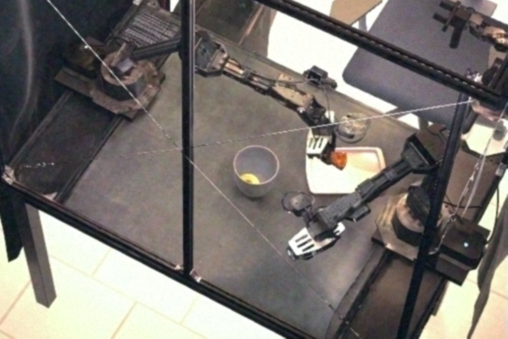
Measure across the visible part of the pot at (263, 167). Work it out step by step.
True span ≈ 14.0 cm
Opposite edges: (255, 145), (255, 196)
Span in pixels = 196 − 145 = 51 px
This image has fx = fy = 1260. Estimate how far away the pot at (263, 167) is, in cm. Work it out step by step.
Depth = focal length × true span / span in pixels = 1260 × 14.0 / 51 = 345.9 cm
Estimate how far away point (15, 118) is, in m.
3.488
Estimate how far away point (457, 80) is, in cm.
215.4
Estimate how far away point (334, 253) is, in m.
3.429
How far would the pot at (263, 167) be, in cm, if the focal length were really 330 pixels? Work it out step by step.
Depth = focal length × true span / span in pixels = 330 × 14.0 / 51 = 90.6 cm
